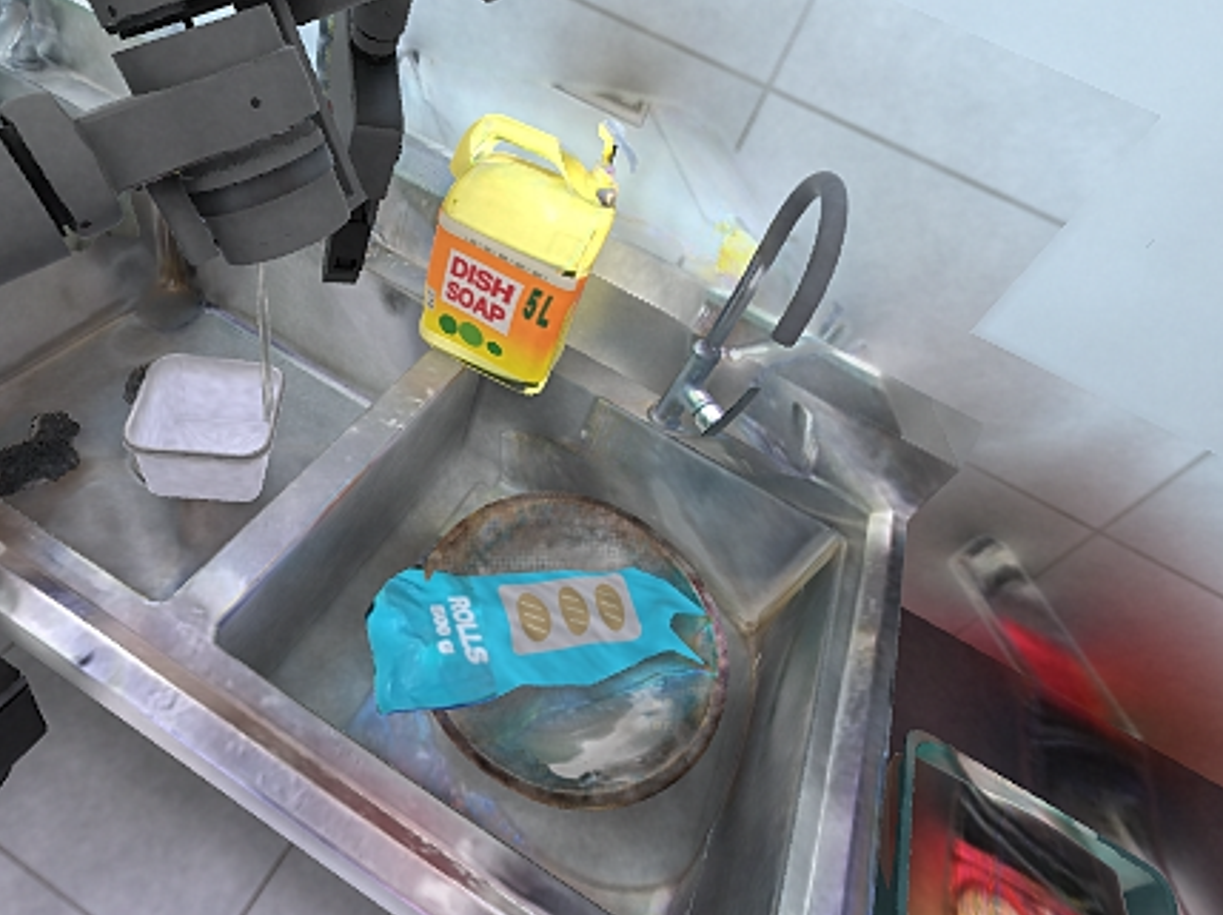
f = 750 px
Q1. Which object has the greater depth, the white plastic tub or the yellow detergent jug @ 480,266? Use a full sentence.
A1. Between the yellow detergent jug @ 480,266 and the white plastic tub, the one that lies farther from the camera is the white plastic tub.

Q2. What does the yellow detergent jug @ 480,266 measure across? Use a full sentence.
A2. The yellow detergent jug @ 480,266 measures 18.3 centimeters across.

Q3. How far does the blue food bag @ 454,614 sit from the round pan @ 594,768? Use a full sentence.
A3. The actual distance between the round pan @ 594,768 and the blue food bag @ 454,614 is close to 22.6 centimeters.

